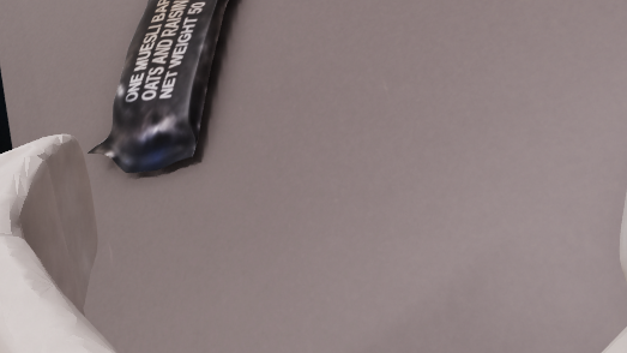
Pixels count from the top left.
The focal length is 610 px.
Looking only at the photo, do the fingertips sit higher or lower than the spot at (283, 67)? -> The fingertips are lower in the photo.
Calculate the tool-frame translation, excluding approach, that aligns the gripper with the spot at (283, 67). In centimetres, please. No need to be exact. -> Shift 3 cm left and 2 cm down.
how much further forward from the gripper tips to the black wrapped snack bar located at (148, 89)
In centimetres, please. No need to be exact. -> Close to 16 cm.
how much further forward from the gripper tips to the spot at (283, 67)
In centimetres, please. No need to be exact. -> Close to 15 cm.
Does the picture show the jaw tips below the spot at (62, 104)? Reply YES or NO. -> YES.
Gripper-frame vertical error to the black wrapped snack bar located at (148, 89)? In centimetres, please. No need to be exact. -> It's 3 cm down in the gripper's frame.
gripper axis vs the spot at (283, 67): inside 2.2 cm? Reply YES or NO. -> NO
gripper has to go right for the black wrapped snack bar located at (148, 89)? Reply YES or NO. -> NO
